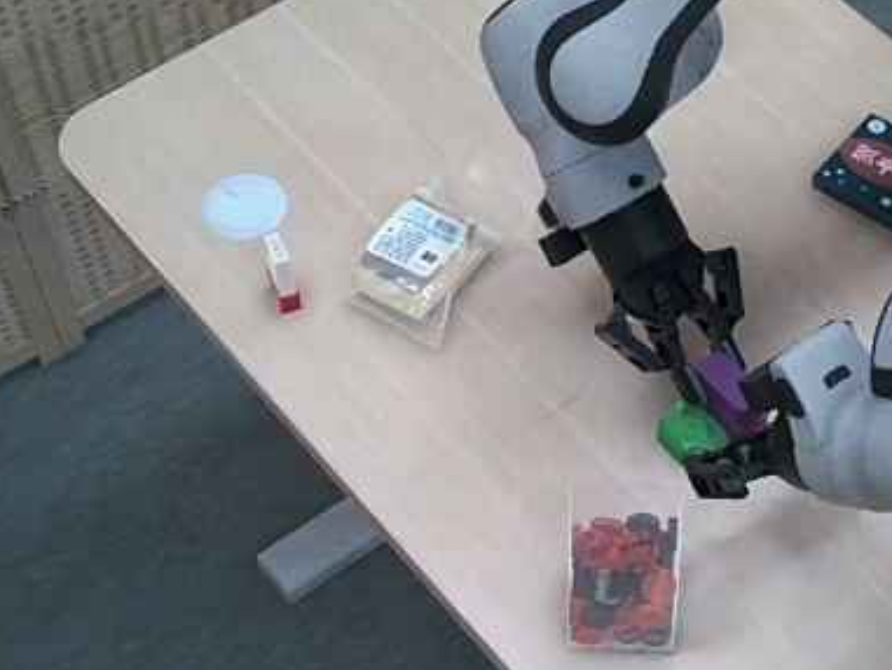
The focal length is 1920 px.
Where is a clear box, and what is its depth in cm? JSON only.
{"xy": [605, 612], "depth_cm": 143.4}
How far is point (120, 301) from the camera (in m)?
2.55
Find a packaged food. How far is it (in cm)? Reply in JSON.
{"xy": [417, 282], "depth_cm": 162.6}
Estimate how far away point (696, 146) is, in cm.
176.5
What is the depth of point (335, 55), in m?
1.84
